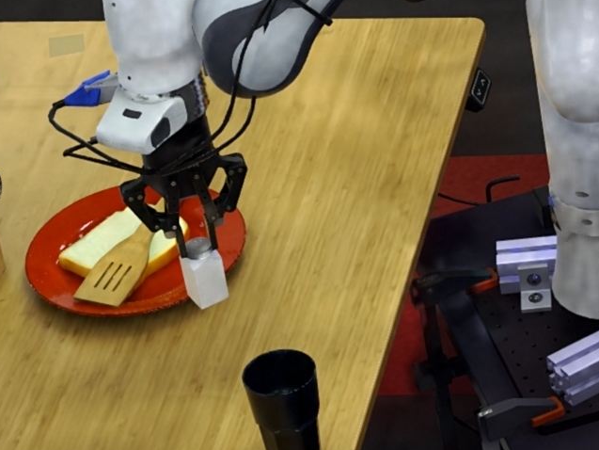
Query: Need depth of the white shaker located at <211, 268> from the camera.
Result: 3.57 meters
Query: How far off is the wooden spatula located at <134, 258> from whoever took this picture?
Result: 3.85 meters
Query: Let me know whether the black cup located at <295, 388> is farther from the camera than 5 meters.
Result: no
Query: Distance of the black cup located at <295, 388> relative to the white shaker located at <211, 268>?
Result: 0.16 meters
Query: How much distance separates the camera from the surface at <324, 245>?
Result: 3.86 meters
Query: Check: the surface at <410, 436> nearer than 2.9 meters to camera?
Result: no
